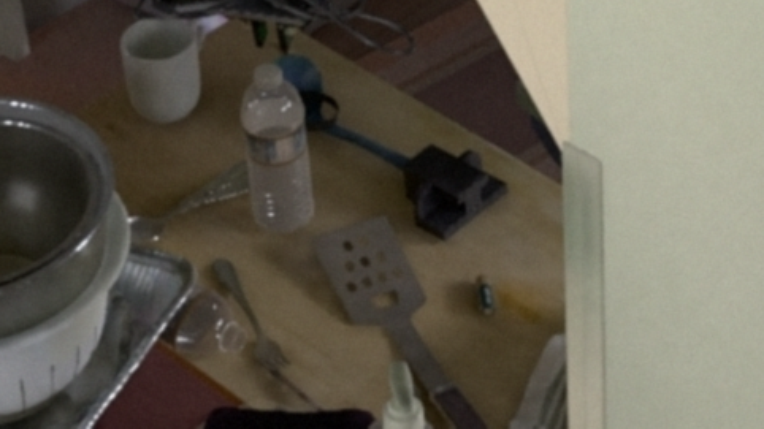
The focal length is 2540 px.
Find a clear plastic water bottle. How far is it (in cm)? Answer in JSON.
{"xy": [276, 197], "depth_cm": 264.1}
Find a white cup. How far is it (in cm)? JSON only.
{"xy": [148, 45], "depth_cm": 283.7}
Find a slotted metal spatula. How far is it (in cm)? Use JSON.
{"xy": [462, 417], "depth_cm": 243.2}
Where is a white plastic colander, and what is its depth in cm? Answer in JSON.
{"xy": [5, 390], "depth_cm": 215.6}
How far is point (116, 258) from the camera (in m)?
2.178
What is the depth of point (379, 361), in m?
2.525
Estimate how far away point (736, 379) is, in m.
1.367
